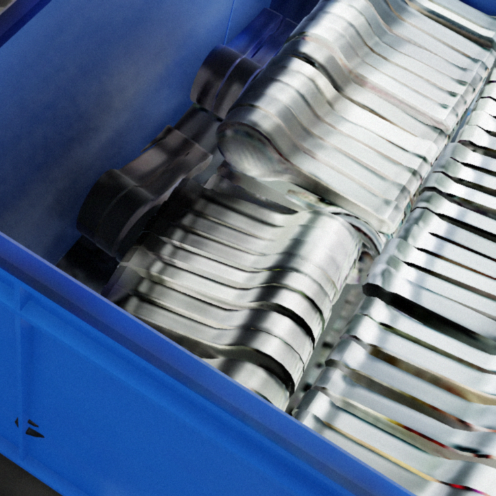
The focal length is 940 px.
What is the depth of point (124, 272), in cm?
64.1
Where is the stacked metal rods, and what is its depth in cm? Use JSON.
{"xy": [321, 250], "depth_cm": 63.8}
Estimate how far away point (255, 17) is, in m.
0.875
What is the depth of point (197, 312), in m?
0.625
